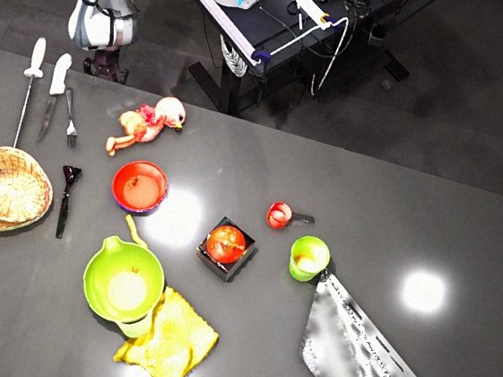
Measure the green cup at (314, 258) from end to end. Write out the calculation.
True size ≈ 9.2 cm
Edges: (290, 258), (328, 258)
Apparent size = 328 − 290 = 38 px
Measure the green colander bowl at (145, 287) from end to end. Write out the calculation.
True size ≈ 18.6 cm
Edges: (109, 320), (138, 245)
Apparent size = √((138 − 109)² + (320 − 245)²) = 80 px
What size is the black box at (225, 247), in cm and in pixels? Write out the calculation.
True size ≈ 12.7 cm
Edges: (208, 268), (242, 229)
Apparent size = √((242 − 208)² + (268 − 229)²) = 52 px
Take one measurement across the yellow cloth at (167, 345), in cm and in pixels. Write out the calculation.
True size ≈ 17.3 cm
Edges: (147, 372), (194, 311)
Apparent size = √((194 − 147)² + (372 − 311)²) = 77 px
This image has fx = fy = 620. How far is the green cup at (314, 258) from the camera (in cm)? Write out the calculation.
Depth = focal length × true size / apparent size = 620 × 9.2 / 38 = 150.1 cm
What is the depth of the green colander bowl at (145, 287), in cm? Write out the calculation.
Depth = focal length × true size / apparent size = 620 × 18.6 / 80 = 144.2 cm
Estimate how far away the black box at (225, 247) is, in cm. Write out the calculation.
Depth = focal length × true size / apparent size = 620 × 12.7 / 52 = 151.4 cm
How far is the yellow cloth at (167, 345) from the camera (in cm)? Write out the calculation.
Depth = focal length × true size / apparent size = 620 × 17.3 / 77 = 139.3 cm
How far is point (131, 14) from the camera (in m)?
1.647
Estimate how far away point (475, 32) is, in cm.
298.9
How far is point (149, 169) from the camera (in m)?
1.635
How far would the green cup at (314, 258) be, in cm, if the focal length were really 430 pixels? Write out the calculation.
Depth = focal length × true size / apparent size = 430 × 9.2 / 38 = 104.1 cm
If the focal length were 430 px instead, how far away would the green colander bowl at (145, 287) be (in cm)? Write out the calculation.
Depth = focal length × true size / apparent size = 430 × 18.6 / 80 = 100.0 cm
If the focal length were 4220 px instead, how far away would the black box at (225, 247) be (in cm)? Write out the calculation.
Depth = focal length × true size / apparent size = 4220 × 12.7 / 52 = 1030.7 cm
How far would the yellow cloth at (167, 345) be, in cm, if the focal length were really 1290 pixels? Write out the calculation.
Depth = focal length × true size / apparent size = 1290 × 17.3 / 77 = 289.8 cm
